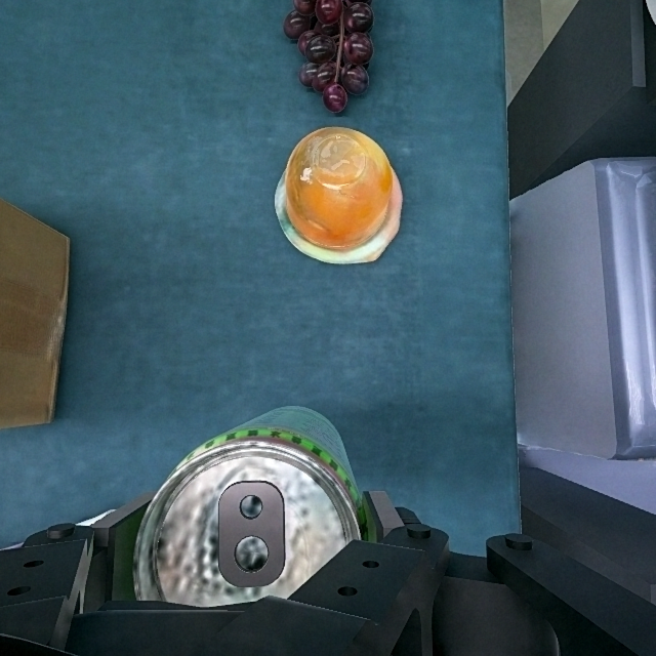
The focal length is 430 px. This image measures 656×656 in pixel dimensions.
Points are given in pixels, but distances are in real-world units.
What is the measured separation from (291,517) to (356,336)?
0.204 meters

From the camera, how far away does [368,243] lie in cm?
30.9

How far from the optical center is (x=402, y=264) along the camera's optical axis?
310 millimetres

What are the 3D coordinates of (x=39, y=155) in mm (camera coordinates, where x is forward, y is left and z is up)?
(318, 213, 127)

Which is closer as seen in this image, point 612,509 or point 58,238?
point 58,238

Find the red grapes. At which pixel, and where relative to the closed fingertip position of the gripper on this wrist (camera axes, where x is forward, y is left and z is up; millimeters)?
(325, 75), offset (179, -16, 240)

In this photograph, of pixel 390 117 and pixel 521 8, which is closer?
pixel 390 117

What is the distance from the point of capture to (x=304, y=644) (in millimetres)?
39

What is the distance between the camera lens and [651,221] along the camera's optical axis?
35.5 cm

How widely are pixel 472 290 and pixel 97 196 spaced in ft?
0.918

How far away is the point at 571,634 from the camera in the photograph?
60 millimetres

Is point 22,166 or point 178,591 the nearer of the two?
point 178,591

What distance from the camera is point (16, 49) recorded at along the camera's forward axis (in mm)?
329

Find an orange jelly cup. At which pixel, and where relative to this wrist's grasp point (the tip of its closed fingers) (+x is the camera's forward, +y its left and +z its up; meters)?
[341, 191], offset (0.128, -0.027, 0.141)

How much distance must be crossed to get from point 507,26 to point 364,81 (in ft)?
3.816

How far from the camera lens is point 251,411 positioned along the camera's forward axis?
0.296 meters

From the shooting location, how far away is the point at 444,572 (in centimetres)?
8.1

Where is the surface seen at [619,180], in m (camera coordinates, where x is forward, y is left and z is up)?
(0.369, -0.249, 0.126)
